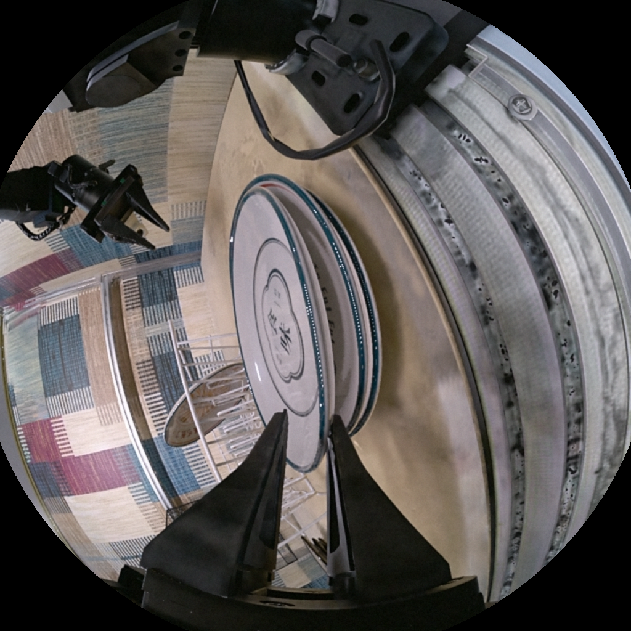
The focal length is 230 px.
For alignment with the white dish rack at (217,472), how should the TCP move sideways and vertically in the tool frame?
Translate 9.3 centimetres to the left and 12.9 centimetres down.
Along the approach vector, what's the offset from the TCP to the white dish rack at (217,472)?
The white dish rack at (217,472): 2.2 centimetres.
